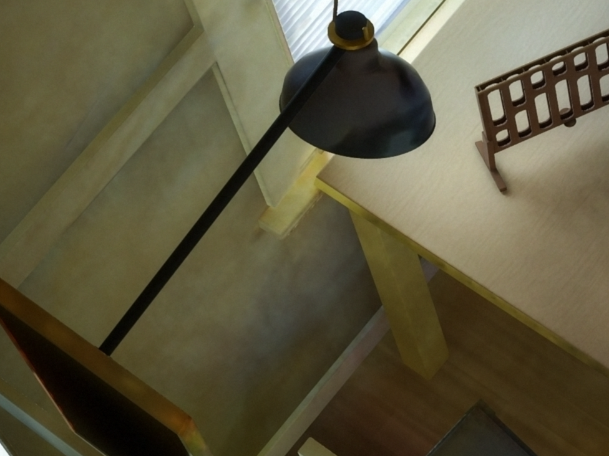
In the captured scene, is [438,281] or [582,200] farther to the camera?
[438,281]

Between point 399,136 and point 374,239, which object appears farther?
point 374,239

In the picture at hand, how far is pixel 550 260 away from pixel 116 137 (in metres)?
0.766

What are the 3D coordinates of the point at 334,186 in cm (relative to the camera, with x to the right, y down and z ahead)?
(4.7, -6.5, 444.2)

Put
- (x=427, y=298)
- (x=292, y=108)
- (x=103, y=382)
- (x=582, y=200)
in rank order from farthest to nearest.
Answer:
(x=427, y=298), (x=582, y=200), (x=292, y=108), (x=103, y=382)

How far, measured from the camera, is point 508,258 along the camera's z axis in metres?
4.335

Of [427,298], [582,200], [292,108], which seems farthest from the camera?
[427,298]

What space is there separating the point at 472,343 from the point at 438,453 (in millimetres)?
644

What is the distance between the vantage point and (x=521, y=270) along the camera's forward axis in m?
4.323

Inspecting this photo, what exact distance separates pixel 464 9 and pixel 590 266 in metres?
0.505

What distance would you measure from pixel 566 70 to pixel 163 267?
773mm

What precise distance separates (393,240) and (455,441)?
351mm

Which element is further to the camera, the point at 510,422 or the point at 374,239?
the point at 510,422

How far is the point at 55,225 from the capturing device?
3.930 metres

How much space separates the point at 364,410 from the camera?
16.645 feet

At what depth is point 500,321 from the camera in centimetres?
510.4

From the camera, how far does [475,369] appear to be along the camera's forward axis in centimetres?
507.2

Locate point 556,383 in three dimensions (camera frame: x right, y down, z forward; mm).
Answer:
(449, 277, 5033)

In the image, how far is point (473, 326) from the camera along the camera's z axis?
201.12 inches

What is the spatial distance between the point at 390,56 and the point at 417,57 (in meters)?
0.658

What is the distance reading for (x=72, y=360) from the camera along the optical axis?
125.79 inches

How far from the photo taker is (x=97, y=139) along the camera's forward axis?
3.919 metres

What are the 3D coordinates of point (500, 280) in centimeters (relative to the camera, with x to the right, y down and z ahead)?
(29.9, 8.1, 432.2)
